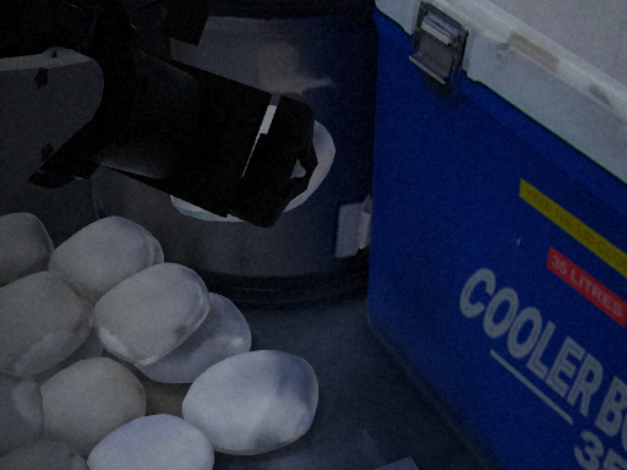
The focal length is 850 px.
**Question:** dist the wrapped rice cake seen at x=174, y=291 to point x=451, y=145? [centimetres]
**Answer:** Approx. 27.2 centimeters

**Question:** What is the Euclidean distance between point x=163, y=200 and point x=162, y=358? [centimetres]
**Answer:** Approx. 14.1 centimeters

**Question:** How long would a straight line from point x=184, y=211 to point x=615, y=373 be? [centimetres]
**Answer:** Approx. 27.0 centimeters

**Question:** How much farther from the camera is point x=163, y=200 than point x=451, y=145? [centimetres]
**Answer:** Approx. 19.0 centimeters

